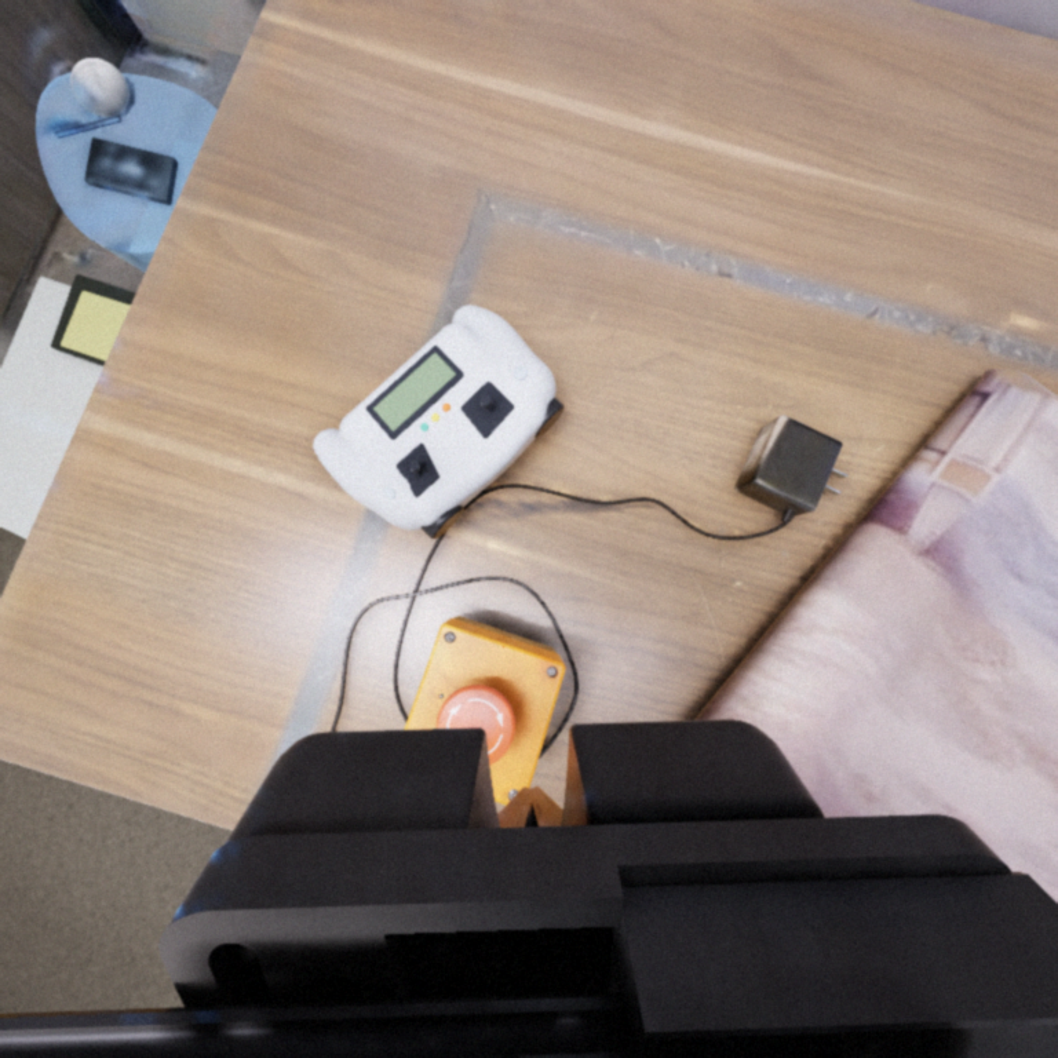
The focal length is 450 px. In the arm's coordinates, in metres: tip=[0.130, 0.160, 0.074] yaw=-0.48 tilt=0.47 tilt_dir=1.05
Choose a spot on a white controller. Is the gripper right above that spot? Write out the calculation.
White controller: at (433, 459)
Spot straight below the gripper: (525, 713)
Error right in the picture: about -0.051 m
Error up in the picture: about 0.144 m
Picture right, in the arm's axes = (cos(yaw), sin(yaw)) = (cos(-0.48), sin(-0.48)) = (0.887, -0.462)
Picture up, in the arm's axes = (-sin(yaw), cos(yaw)) = (0.462, 0.887)
Move = error right * picture right + error up * picture up = -0.051 * (0.887, -0.462) + 0.144 * (0.462, 0.887) = (0.021, 0.151) m
New position = tip + move = (0.130, 0.160) + (0.021, 0.151) = (0.151, 0.311) m
Distance to move = sqrt(0.021^2 + 0.151^2) = 0.152 m
Lined up (within 0.02 m)? 0.152 >= 0.02, so no
